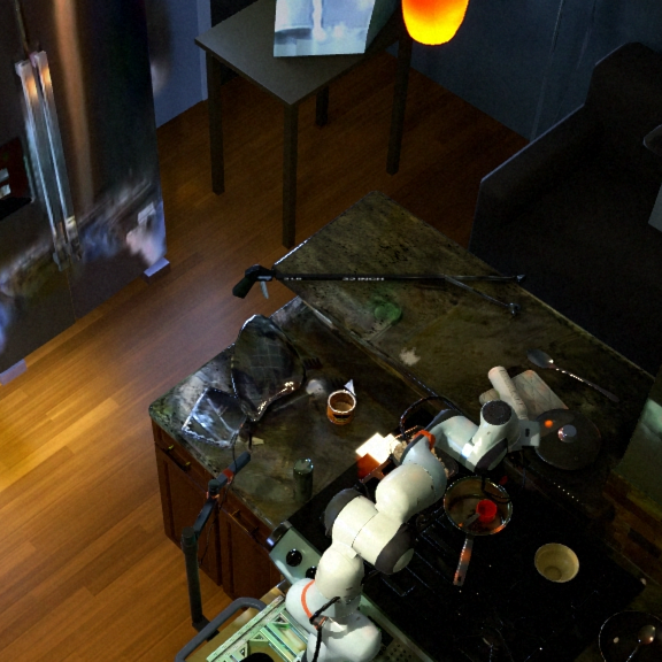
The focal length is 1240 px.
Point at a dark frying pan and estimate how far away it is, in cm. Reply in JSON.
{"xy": [625, 634], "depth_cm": 321.7}
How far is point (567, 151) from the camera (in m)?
4.80
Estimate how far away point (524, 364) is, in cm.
356.1
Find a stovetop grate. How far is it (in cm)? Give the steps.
Location: (479, 592)
Edge pixels: (496, 573), (558, 637)
Size in the image = √((558 − 496)² + (637 − 573)²) = 89 px
Physical size ≈ 22.7 cm
Depth = focal length × physical size / size in the image = 1240 × 22.7 / 89 = 316.3 cm
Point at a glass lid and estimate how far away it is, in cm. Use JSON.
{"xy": [570, 446], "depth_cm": 334.6}
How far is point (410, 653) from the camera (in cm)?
321.7
